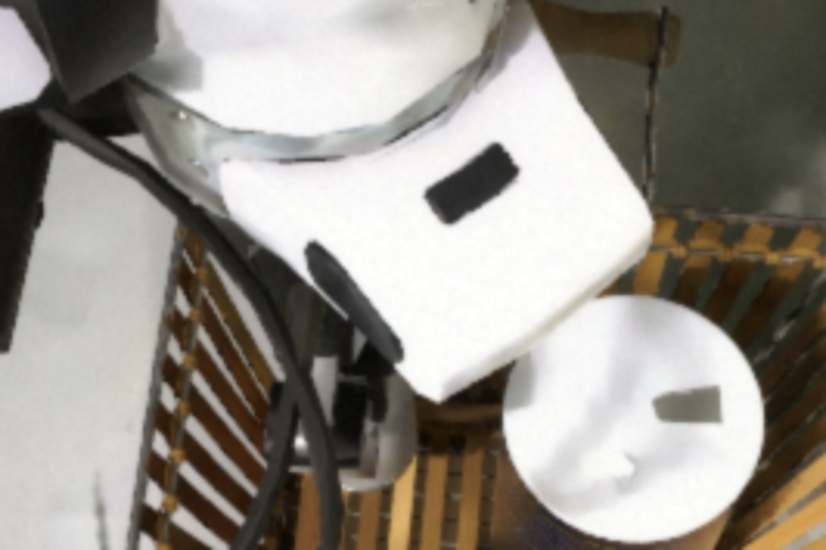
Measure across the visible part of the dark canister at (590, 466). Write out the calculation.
Physical span ≈ 8.3 cm
Endpoints: (497, 457), (747, 482)
Span in pixels = √((747 − 497)² + (482 − 457)²) = 251 px
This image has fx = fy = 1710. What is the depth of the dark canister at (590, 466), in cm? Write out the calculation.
Distance from the camera = focal length × physical span / span in pixels = 1710 × 8.3 / 251 = 56.5 cm
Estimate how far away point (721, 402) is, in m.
0.555
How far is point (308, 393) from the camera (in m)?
0.383
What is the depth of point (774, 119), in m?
0.762
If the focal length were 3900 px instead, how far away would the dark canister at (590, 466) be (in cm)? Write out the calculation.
Distance from the camera = focal length × physical span / span in pixels = 3900 × 8.3 / 251 = 129.0 cm
